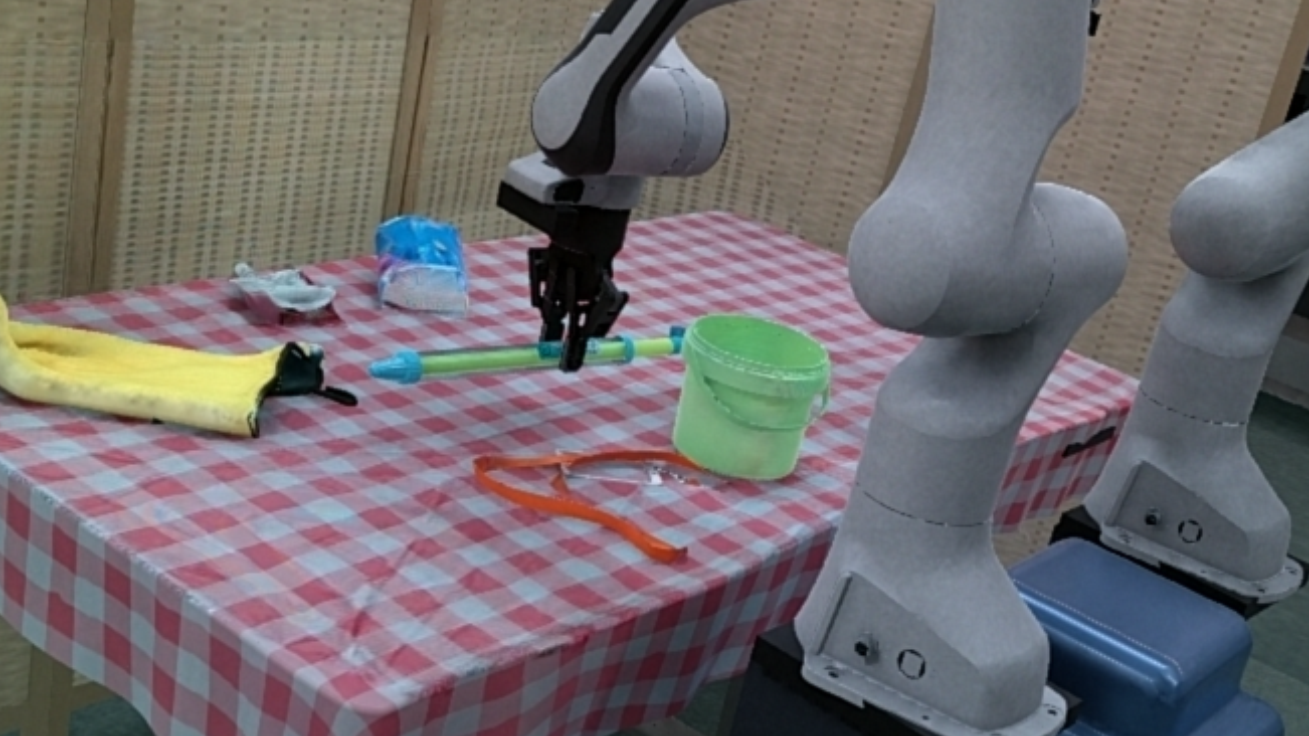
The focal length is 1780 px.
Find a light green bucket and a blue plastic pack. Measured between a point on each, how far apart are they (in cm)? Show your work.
Light green bucket: pixel (759, 393), depth ≈ 166.6 cm
Blue plastic pack: pixel (437, 266), depth ≈ 192.3 cm
Gap across the image ≈ 36.8 cm
Depth gap = 192.3 − 166.6 = 25.7 cm
Straight-line distance = √(gap across the image² + depth gap²) = √(36.8² + 25.7²) = 44.9 cm
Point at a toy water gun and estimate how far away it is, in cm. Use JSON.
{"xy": [479, 360], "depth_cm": 165.1}
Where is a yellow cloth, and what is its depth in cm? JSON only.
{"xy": [59, 366], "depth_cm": 155.0}
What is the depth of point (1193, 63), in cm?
259.5
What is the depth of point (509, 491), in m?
1.543
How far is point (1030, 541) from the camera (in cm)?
285.2
